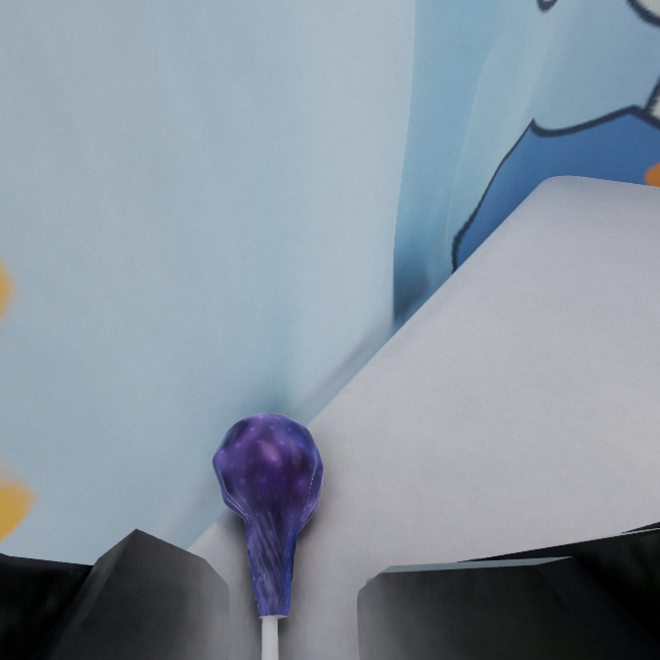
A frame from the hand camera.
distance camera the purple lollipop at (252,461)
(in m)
about 0.10 meters
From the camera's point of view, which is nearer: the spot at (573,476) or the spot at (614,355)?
the spot at (573,476)
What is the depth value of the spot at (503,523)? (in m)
about 0.11 meters
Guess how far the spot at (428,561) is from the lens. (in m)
about 0.11 meters
